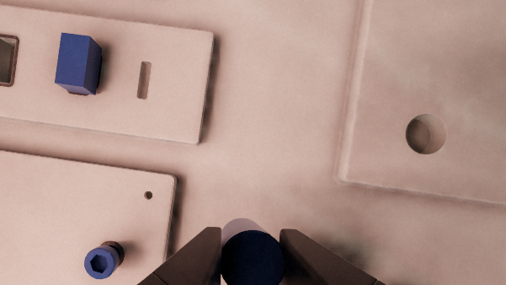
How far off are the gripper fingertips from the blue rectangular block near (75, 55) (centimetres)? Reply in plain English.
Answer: Roughly 10.9cm.
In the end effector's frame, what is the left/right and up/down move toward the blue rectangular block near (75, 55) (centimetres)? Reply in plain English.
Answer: Shift 6.7cm left and 4.5cm up.
